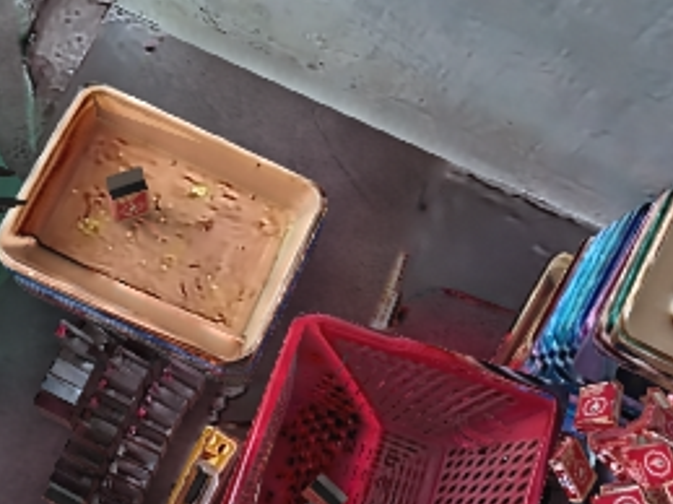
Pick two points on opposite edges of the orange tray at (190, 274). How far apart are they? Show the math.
Actual size ≈ 43.1 cm
Opposite edges: (36, 163), (288, 285)
Apparent size = √((288 − 36)² + (285 − 163)²) = 280 px
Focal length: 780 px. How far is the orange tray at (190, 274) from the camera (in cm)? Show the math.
Depth = focal length × actual size / apparent size = 780 × 43.1 / 280 = 120.1 cm
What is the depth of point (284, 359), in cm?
116.7
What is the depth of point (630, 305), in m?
1.278
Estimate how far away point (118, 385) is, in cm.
123.6
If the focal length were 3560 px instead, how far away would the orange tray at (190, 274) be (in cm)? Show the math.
Depth = focal length × actual size / apparent size = 3560 × 43.1 / 280 = 548.0 cm
